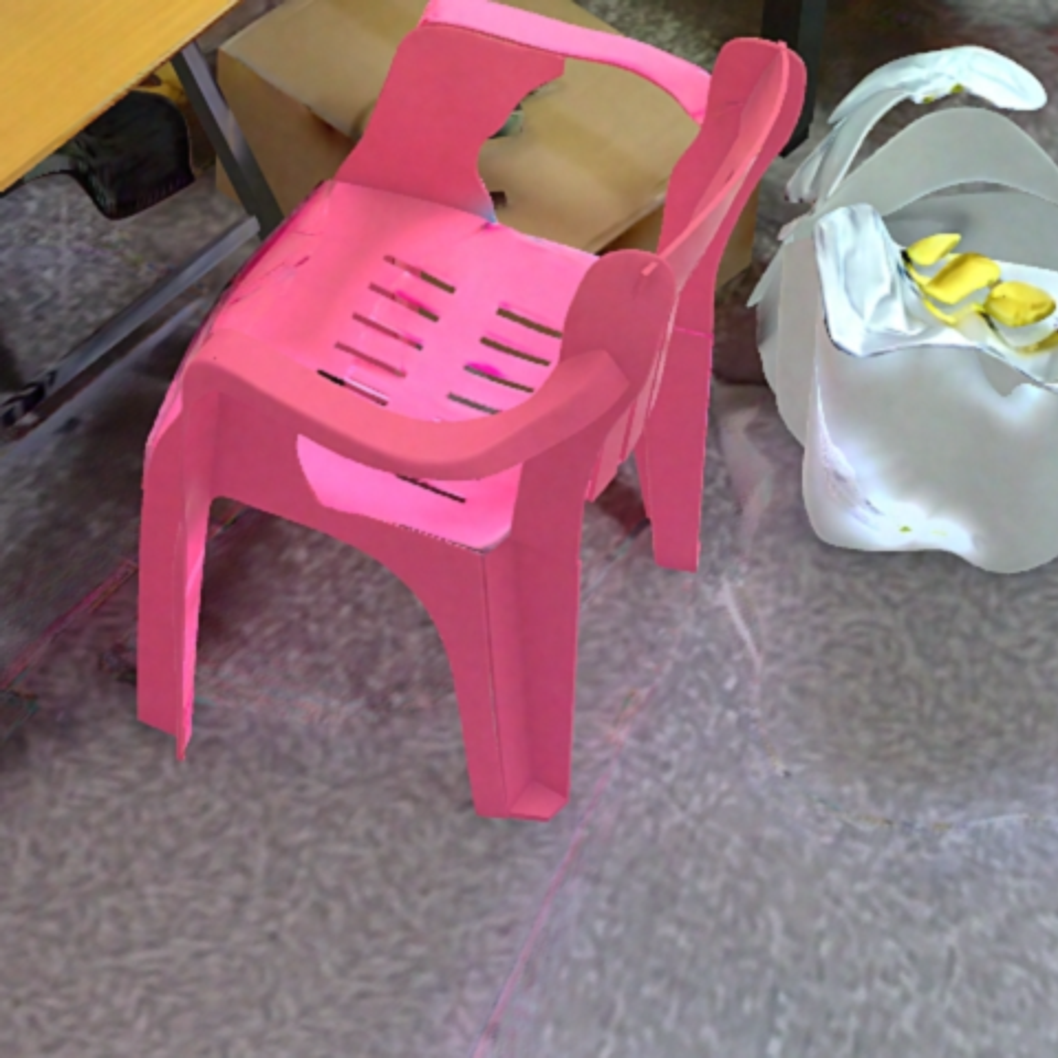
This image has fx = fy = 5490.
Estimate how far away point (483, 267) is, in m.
4.683
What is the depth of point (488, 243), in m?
4.693
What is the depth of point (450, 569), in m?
4.467
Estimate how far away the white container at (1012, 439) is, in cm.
488.0
